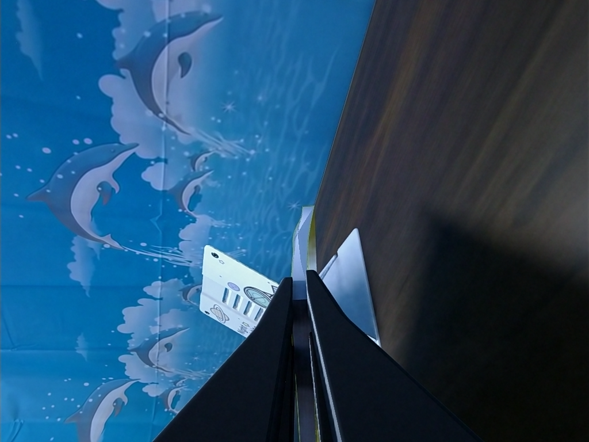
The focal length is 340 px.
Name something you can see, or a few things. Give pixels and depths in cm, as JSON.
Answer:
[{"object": "white folding book stand", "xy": [215, 275], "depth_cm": 37.8}]

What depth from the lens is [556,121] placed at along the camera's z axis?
17.3 centimetres

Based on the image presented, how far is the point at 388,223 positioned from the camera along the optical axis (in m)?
0.33

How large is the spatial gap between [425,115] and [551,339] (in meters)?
0.19

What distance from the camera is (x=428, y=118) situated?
0.28 m

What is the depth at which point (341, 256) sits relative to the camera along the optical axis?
1.402ft

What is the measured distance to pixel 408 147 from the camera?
30.4 centimetres

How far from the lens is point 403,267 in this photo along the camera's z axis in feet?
0.97

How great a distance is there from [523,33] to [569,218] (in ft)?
0.37

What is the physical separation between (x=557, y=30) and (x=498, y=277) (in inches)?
5.41

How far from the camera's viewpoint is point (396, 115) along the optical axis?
0.33 m

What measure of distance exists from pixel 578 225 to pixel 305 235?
130mm

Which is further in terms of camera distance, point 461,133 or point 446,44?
point 446,44

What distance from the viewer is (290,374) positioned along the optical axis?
3.80 inches

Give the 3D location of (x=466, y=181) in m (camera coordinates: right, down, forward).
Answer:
(0.118, -0.028, 0.232)

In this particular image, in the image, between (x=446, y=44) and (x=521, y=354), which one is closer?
(x=521, y=354)

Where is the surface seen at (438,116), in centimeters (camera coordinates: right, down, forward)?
(11.4, -8.3, 26.6)

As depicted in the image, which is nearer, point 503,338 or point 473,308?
point 503,338
